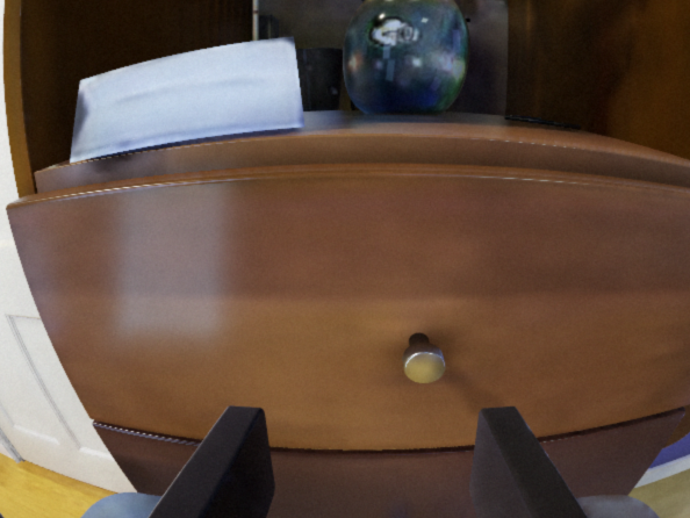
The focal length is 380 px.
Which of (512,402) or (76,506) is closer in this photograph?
(512,402)

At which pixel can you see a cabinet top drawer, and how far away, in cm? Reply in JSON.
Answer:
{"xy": [451, 322], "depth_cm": 12.6}

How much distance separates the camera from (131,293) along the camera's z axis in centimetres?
12.9

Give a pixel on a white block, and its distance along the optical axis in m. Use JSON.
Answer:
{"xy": [232, 78], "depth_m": 0.129}

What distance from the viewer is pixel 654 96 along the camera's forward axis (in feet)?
0.556

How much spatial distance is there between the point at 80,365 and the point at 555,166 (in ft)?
0.733

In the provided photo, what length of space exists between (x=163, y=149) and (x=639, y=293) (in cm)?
19.1

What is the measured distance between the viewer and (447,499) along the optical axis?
17.4 centimetres

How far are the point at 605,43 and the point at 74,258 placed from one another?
36.1 centimetres

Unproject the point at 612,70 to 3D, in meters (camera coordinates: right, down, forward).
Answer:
(0.198, -0.146, 0.210)

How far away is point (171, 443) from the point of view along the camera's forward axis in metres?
0.165

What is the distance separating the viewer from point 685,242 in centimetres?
10.7

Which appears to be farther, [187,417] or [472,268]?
[187,417]

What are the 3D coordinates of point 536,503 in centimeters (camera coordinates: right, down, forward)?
(2.3, 3.0, 3.6)

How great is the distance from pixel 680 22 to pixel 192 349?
310mm

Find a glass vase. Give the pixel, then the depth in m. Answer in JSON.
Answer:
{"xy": [414, 65], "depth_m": 0.222}

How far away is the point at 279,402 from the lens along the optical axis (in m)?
0.146

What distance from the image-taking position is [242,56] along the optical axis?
0.130 meters

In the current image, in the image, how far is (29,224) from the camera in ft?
0.394

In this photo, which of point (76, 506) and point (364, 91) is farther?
point (76, 506)
